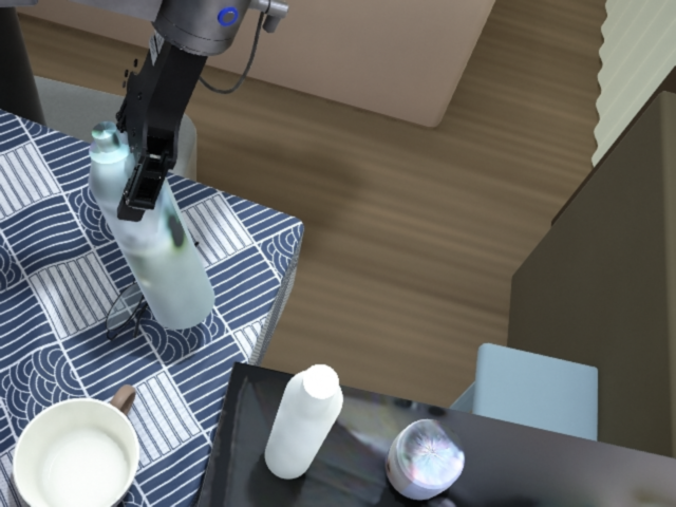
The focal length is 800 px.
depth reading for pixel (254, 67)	73.8 inches
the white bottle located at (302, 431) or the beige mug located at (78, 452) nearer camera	the white bottle
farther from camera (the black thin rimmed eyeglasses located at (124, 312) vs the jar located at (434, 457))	the black thin rimmed eyeglasses
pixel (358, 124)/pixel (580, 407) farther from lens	pixel (358, 124)
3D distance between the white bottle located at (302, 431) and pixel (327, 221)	48.6 inches
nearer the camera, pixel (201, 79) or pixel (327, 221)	pixel (201, 79)
